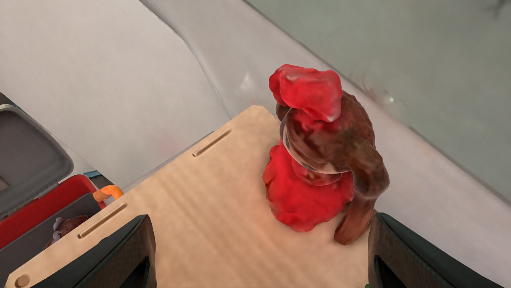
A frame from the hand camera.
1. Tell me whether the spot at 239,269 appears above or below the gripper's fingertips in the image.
Below
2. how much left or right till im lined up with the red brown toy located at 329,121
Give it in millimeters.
Right: 34mm
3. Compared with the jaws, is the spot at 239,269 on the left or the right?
Left
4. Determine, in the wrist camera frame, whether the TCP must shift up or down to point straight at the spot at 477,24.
Up
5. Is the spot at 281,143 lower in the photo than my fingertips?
No
